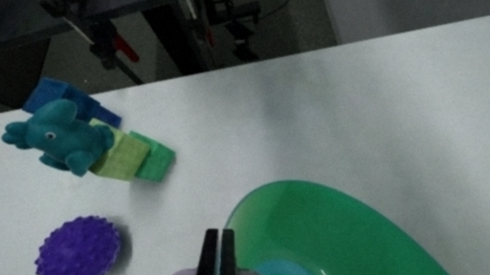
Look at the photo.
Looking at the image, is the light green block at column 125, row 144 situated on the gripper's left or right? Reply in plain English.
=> Confirmed: left.
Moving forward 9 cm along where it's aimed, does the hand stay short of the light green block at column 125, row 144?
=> yes
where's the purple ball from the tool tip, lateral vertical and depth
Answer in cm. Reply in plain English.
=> Roughly 17.6 cm left, 7.7 cm down and 9.3 cm forward.
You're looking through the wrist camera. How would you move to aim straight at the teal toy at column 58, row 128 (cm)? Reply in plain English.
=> The move is 14.2 cm left and 6.2 cm up.
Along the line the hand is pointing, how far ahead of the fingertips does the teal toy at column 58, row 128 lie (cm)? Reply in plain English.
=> About 6.5 cm along the axis.
